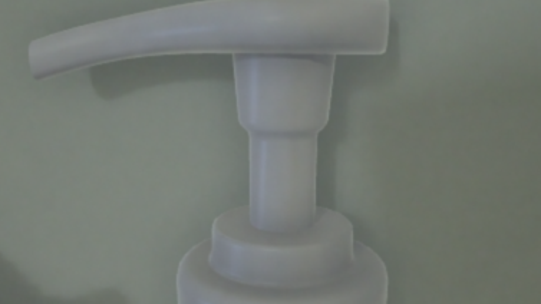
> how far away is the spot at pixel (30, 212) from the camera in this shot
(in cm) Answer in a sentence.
From where the picture was taken, the spot at pixel (30, 212) is about 8.4 centimetres away.
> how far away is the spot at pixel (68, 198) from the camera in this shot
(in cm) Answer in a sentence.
From where the picture was taken, the spot at pixel (68, 198) is about 8.3 centimetres away.
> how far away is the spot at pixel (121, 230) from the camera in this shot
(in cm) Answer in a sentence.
From where the picture was taken, the spot at pixel (121, 230) is about 8.4 centimetres away.
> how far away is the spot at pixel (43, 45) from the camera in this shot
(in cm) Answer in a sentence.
From where the picture was taken, the spot at pixel (43, 45) is about 6.3 centimetres away.
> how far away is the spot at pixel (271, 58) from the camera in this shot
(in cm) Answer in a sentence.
From where the picture was taken, the spot at pixel (271, 58) is about 6.0 centimetres away.
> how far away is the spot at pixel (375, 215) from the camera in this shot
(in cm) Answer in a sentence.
From where the picture was taken, the spot at pixel (375, 215) is about 7.8 centimetres away.
